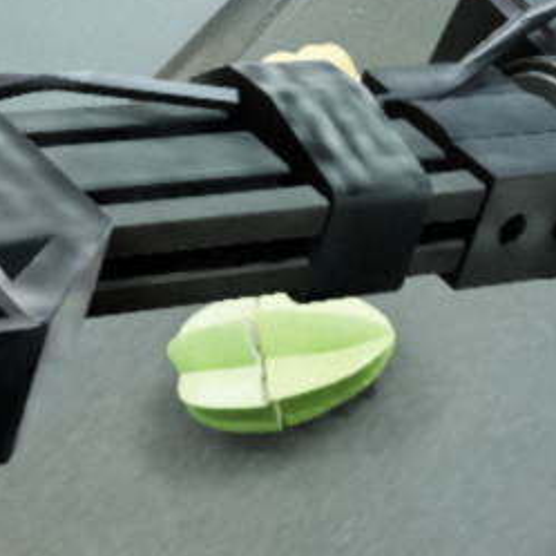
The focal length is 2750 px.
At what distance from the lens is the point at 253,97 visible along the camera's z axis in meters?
0.52

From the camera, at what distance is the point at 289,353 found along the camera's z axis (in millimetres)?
948

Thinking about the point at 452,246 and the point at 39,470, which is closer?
the point at 452,246

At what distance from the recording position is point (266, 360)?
37.33 inches

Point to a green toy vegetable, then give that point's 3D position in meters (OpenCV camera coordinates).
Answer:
[295, 347], at (0.006, 0.024, 0.947)

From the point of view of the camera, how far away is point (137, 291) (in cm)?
48.9

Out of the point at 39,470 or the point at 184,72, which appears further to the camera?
the point at 184,72

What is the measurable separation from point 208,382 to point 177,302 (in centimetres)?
45.3

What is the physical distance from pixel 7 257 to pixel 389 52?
2.049ft

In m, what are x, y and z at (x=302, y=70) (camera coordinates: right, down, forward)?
(0.005, -0.040, 0.534)

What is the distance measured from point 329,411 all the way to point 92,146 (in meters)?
0.48

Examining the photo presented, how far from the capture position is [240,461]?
3.169ft

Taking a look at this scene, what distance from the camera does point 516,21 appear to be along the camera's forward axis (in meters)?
0.57

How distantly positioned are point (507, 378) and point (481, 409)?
0.01 m

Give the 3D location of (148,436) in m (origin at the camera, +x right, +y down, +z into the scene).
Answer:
(-0.046, 0.057, 0.982)

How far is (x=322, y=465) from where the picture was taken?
0.96m

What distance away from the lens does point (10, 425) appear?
0.44 m
